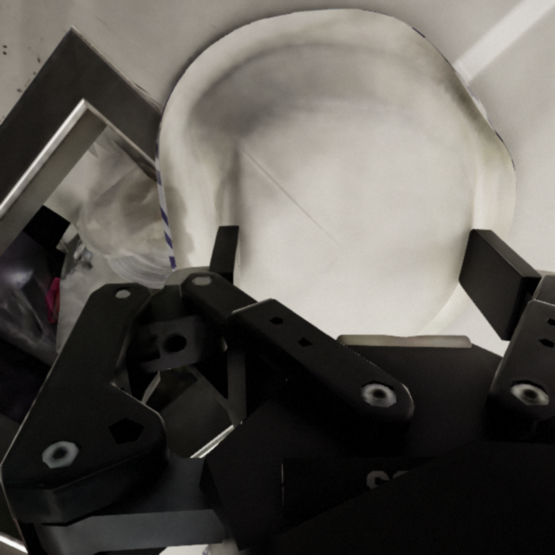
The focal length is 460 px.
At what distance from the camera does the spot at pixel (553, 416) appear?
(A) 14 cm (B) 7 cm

B

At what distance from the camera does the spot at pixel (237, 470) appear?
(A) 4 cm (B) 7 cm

B

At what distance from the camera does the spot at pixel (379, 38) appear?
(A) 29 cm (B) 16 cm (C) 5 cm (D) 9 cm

B

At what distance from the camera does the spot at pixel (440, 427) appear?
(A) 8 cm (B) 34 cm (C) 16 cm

A

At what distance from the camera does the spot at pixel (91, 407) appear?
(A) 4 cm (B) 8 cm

B

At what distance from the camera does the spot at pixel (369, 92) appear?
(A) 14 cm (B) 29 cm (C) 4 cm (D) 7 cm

A

